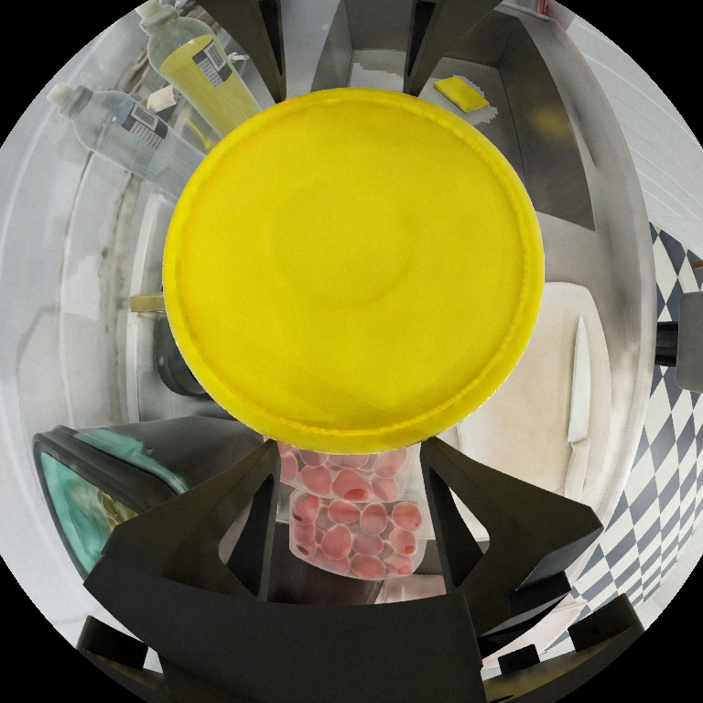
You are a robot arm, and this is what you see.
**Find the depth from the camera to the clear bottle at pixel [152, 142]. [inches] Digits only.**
6

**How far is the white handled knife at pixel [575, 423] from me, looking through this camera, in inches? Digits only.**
10

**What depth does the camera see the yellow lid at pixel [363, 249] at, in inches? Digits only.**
4

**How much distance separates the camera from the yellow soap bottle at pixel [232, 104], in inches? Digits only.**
7

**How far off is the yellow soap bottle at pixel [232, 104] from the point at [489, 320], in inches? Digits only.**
11

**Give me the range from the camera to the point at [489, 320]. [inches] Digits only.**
4

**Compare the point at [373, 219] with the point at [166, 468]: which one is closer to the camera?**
point at [373, 219]

